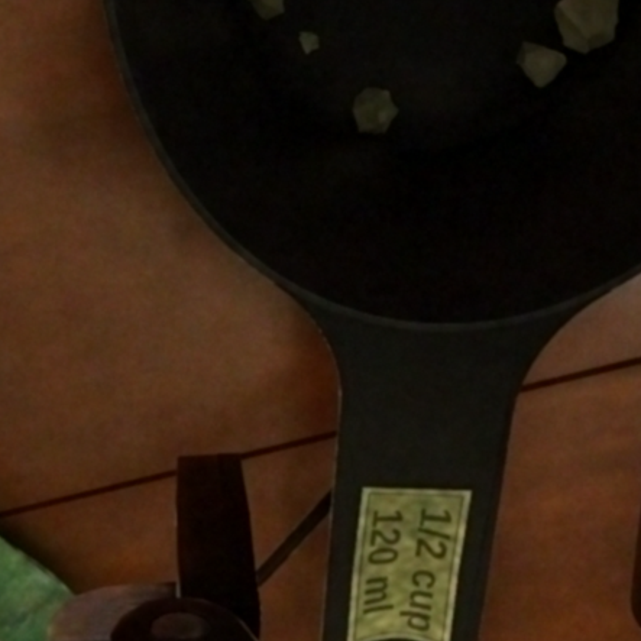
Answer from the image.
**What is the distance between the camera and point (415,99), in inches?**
8.1 inches

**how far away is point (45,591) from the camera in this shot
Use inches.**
9.0 inches

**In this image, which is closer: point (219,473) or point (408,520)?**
Point (219,473)

